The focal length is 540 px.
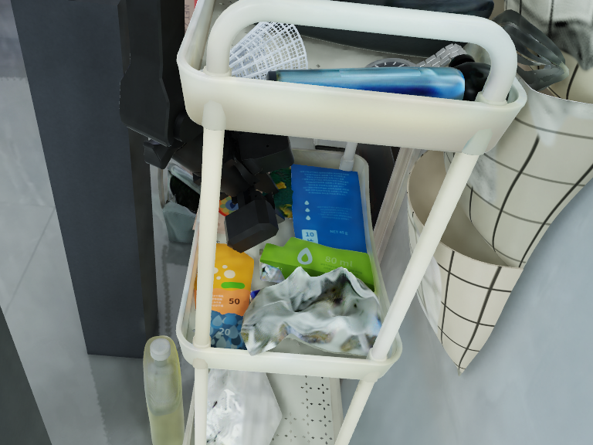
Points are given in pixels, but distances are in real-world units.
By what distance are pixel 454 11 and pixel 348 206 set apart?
35.5 cm

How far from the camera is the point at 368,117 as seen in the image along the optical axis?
1.187 feet

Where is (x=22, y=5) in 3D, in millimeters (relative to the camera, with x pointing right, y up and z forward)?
(-359, 286, 691)

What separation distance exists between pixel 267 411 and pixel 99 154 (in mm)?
480

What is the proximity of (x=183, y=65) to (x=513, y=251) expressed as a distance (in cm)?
30.7

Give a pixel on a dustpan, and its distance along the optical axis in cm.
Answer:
(179,231), 151.4 cm

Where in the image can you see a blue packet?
(317,202)

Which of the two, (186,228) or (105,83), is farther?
(186,228)

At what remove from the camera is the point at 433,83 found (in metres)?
0.368

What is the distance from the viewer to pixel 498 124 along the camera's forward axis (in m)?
0.369

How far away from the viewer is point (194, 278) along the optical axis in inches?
25.06

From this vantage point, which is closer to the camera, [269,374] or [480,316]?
[480,316]

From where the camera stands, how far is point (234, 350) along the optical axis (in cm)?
54.0

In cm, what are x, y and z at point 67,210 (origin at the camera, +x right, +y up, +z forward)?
(-40.4, 2.1, 93.5)

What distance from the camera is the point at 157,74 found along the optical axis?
1.576 ft

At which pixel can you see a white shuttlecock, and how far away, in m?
[252, 33], 0.382 m

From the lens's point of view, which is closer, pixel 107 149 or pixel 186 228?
pixel 107 149

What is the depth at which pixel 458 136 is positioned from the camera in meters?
0.375

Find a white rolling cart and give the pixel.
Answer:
(479,133)

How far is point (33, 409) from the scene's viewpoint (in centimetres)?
51.7

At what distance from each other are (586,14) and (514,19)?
5.7 centimetres

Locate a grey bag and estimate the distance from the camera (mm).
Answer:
(328, 311), 606 mm
